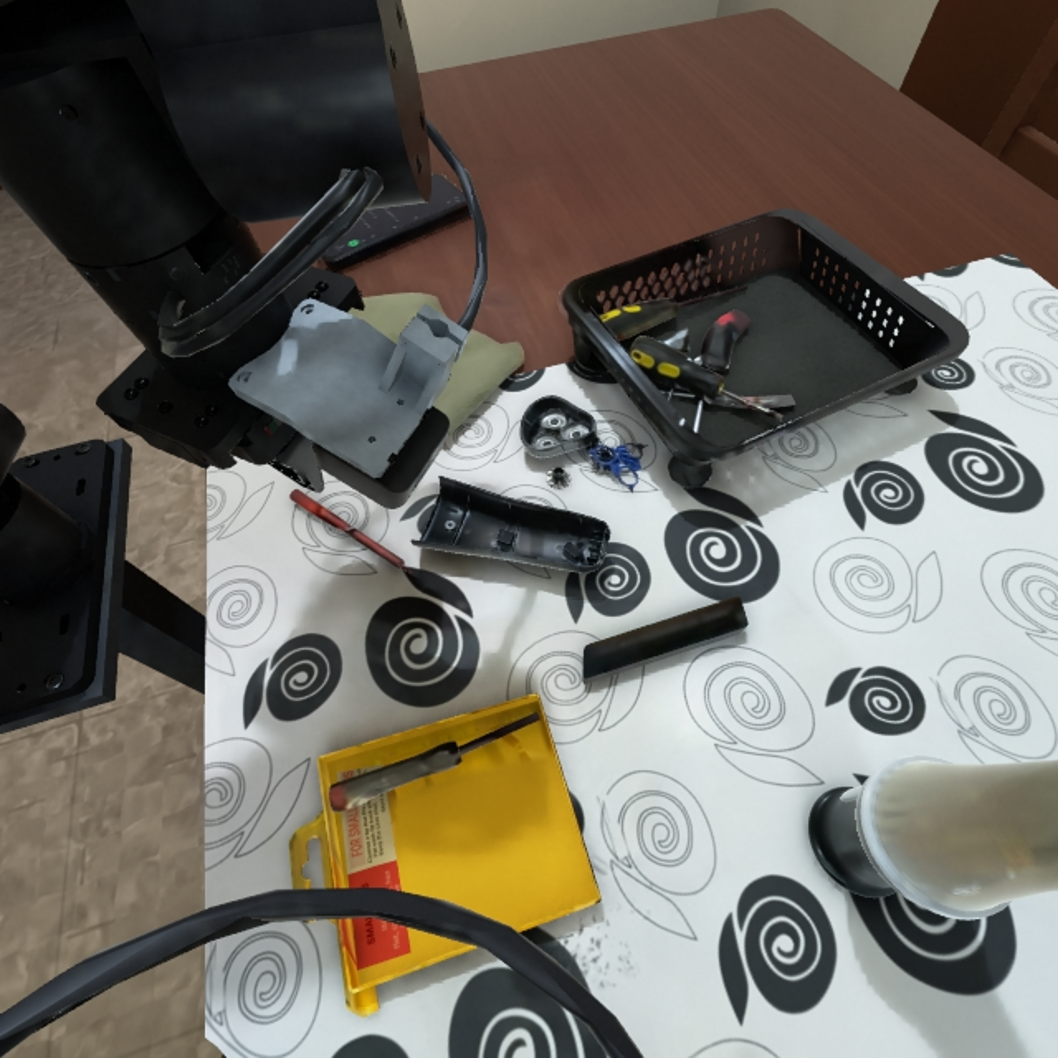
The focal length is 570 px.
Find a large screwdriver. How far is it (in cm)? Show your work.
Pixel: (686, 372)
Opposite edges: (630, 347), (768, 416)
Span in pixels = sqrt((768 - 630)**2 + (416 - 347)**2) = 154 px
Actual span ~ 11.4 cm
Distance from the camera = focal length * actual span / span in pixels = 570 * 11.4 / 154 = 42.2 cm
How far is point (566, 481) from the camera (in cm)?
40.8
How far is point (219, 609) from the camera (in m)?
0.371
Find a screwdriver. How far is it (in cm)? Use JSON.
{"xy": [622, 329], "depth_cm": 45.7}
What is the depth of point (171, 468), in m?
1.480
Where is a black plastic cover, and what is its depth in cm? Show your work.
Pixel: (503, 524)
Opposite edges: (504, 560), (520, 500)
Span in pixels = sqrt((520 - 504)**2 + (560 - 500)**2) = 62 px
Actual span ~ 4.2 cm
Distance from the camera = focal length * actual span / span in pixels = 570 * 4.2 / 62 = 38.6 cm
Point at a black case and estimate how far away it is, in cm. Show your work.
Pixel: (683, 640)
Opposite edges: (582, 665), (745, 612)
Span in pixels = sqrt((745 - 582)**2 + (665 - 612)**2) = 171 px
Actual span ~ 10.4 cm
Distance from the camera = focal length * actual span / span in pixels = 570 * 10.4 / 171 = 34.7 cm
